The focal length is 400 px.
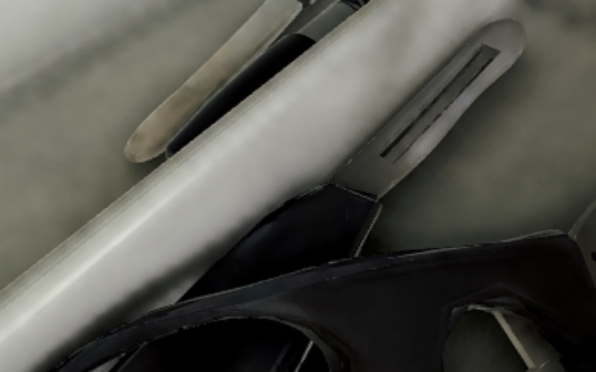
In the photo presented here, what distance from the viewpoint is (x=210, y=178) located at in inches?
2.48

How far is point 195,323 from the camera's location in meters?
0.063

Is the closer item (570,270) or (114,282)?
(114,282)

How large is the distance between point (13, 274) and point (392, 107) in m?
0.108

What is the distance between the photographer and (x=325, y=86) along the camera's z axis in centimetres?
7.6

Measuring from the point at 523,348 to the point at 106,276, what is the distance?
0.072m

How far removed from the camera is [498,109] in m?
0.128

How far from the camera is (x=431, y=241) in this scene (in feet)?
0.349

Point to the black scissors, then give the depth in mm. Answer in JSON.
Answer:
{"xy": [578, 314], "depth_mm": 83}

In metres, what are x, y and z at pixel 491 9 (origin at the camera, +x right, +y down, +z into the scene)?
(0.062, -0.060, 0.139)

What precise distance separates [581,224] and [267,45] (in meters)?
0.095

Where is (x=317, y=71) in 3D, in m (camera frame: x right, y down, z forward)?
(0.003, -0.021, 0.072)

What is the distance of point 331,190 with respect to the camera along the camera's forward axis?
92mm

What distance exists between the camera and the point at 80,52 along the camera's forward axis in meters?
0.127

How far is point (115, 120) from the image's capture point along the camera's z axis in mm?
117

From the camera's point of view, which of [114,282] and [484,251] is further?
[484,251]

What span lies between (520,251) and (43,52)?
14.0cm
